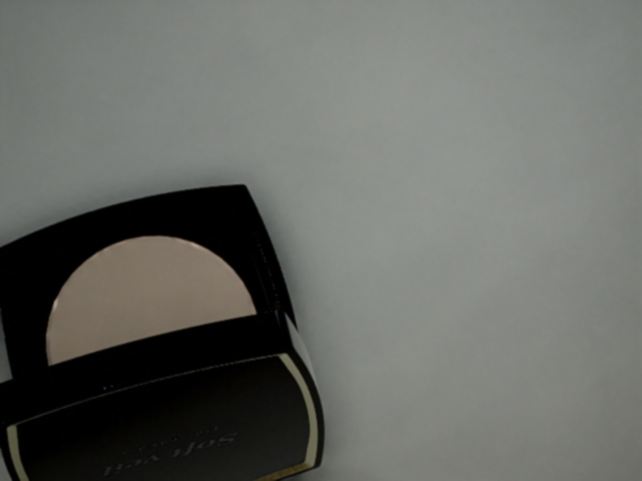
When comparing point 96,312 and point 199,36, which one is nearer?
point 96,312

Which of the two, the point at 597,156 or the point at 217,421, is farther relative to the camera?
the point at 597,156

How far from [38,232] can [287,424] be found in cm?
8.5

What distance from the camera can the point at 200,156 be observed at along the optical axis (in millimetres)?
493

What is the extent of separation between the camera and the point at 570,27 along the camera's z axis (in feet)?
1.638

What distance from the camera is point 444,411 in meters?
0.475

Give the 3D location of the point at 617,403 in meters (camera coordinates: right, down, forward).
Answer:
(0.070, 0.038, 0.474)

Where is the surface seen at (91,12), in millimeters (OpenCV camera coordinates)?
(-58, -57, 504)

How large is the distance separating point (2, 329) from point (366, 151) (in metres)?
0.098

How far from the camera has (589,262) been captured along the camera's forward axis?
0.484m

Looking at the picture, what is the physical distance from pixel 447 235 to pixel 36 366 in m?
0.103

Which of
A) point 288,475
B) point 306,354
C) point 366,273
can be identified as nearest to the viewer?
point 306,354

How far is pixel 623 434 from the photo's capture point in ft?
1.550

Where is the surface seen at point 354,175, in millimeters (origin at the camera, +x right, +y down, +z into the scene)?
(8, -16, 491)

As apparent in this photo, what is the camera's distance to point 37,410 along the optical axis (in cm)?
39.7

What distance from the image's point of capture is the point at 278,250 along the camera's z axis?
1.596 feet

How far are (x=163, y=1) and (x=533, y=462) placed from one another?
0.147 metres

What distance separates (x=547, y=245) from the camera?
485mm

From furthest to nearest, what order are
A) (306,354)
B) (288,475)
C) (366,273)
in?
(366,273) → (288,475) → (306,354)

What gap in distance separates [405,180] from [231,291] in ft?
0.173

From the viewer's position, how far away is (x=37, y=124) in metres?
0.497

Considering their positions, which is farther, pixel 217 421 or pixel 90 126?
pixel 90 126

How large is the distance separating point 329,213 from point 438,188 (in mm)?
27
